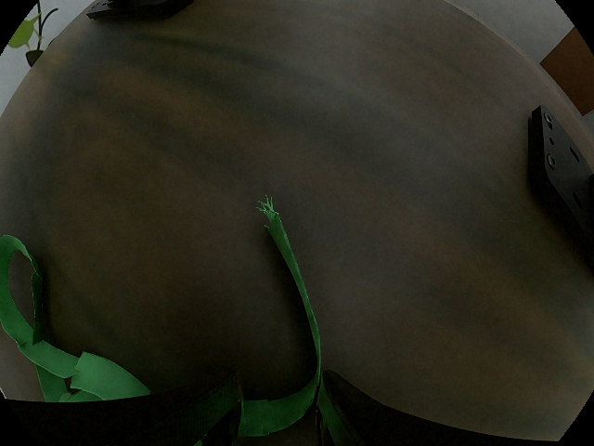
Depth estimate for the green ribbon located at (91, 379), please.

approximately 5.9 cm

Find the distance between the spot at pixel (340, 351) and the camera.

approximately 7.4 cm

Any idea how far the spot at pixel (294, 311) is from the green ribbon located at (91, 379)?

approximately 10.1 cm

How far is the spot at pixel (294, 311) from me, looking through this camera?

approximately 7.7 cm

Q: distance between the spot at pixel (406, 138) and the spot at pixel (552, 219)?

approximately 11.3 cm

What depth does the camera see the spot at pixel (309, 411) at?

approximately 6.9 cm

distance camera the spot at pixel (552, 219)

approximately 8.1 cm

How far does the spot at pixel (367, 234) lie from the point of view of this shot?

approximately 8.1 cm

